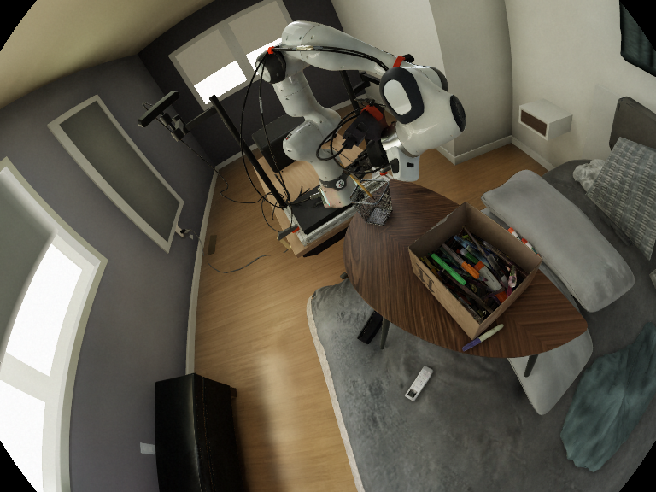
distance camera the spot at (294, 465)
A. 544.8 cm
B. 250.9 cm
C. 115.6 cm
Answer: C
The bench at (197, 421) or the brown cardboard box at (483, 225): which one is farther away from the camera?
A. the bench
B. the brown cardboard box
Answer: A
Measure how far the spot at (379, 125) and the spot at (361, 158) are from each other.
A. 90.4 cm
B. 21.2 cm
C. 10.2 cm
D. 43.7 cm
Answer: C
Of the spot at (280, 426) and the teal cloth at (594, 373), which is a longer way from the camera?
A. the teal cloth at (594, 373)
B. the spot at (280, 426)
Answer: B
